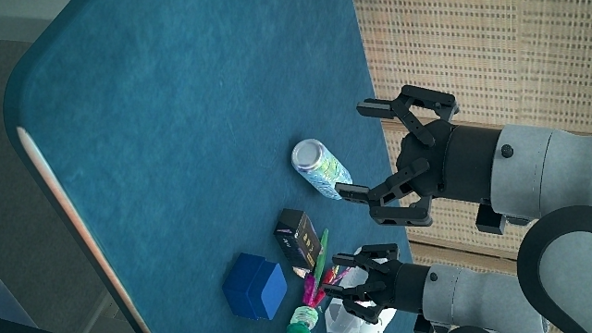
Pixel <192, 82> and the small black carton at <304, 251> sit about 39 cm from each other.
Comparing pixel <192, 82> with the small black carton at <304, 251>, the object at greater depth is the small black carton at <304, 251>.
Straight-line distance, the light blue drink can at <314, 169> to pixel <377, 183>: 42 cm.
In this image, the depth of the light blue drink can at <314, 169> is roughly 132 cm.
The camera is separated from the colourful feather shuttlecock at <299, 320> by 142 cm.
